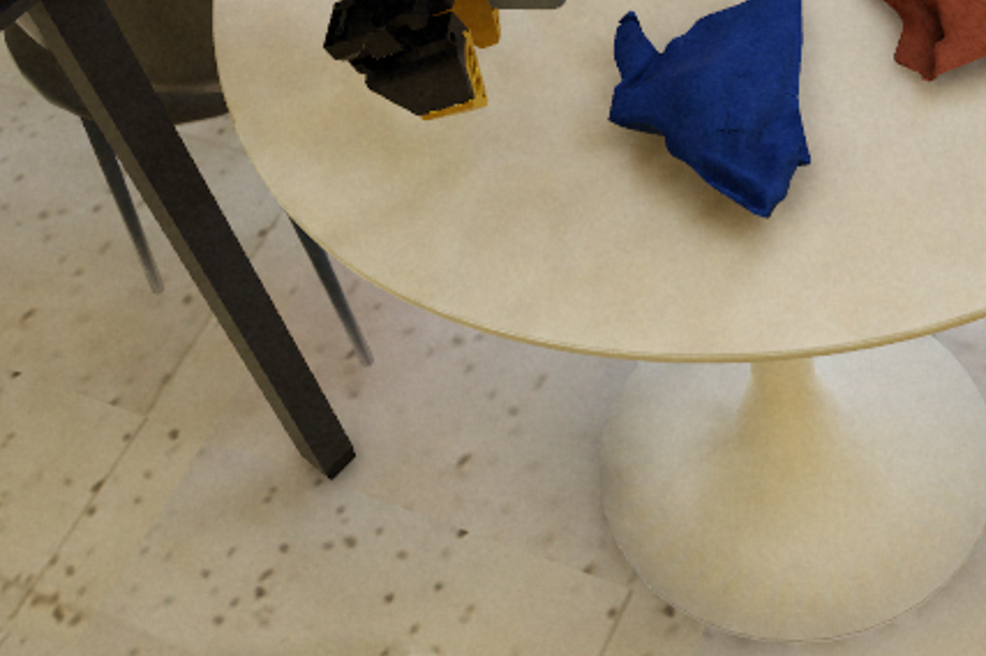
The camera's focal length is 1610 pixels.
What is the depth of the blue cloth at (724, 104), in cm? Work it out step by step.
Physical size ≈ 10.9 cm
Edges: (609, 111), (798, 101)
Size in pixels = √((798 - 609)² + (111 - 101)²) = 189 px
Distance = focal length · physical size / size in pixels = 1610 · 10.9 / 189 = 92.9 cm
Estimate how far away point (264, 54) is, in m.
1.060
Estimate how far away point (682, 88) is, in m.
0.905
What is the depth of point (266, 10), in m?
1.085
